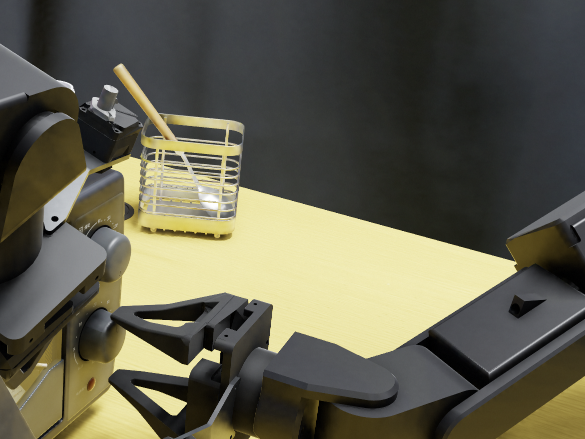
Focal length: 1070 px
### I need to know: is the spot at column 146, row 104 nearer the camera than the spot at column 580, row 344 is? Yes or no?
no

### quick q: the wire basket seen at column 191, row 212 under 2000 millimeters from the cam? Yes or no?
yes

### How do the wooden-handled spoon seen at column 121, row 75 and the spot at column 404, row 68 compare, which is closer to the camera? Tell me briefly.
The wooden-handled spoon seen at column 121, row 75 is nearer the lens.

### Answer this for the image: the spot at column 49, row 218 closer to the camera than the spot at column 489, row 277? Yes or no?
yes

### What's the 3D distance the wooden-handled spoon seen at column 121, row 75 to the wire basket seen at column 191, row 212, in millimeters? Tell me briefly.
Estimated: 158 millimeters.

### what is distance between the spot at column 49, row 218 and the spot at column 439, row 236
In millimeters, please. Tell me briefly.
Best guess: 1204 millimeters.

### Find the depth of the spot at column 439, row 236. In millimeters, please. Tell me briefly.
Maybe 1655 millimeters.

